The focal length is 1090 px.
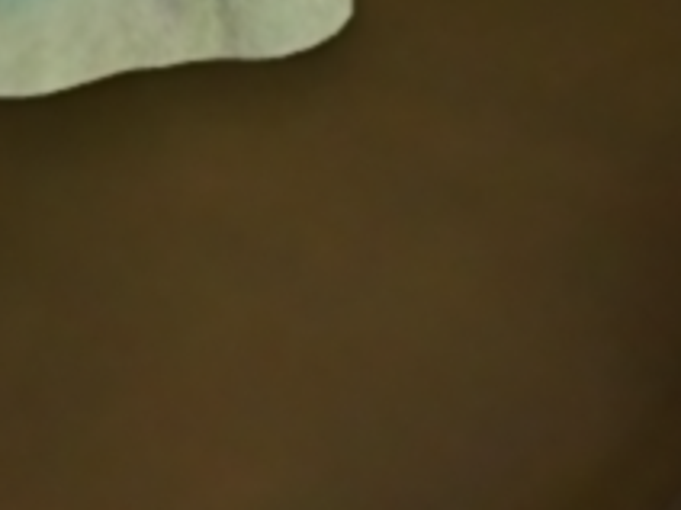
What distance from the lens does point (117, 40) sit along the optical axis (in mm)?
245

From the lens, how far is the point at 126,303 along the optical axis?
239 mm

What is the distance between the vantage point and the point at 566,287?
9.52 inches

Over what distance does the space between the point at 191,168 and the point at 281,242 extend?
3.3cm

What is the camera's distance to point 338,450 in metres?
0.214

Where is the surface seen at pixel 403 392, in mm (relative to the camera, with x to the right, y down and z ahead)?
(13, 28, 223)

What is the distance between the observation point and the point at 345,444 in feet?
0.706

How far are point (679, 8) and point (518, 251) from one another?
11.1 cm

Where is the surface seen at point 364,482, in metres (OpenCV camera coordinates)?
(0.005, 0.044, 0.210)

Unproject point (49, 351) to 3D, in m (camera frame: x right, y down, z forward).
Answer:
(-0.059, 0.020, 0.231)

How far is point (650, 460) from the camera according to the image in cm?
22.5

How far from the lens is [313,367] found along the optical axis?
22.7 centimetres

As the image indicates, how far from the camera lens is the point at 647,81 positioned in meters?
0.288

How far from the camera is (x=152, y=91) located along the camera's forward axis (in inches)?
11.29
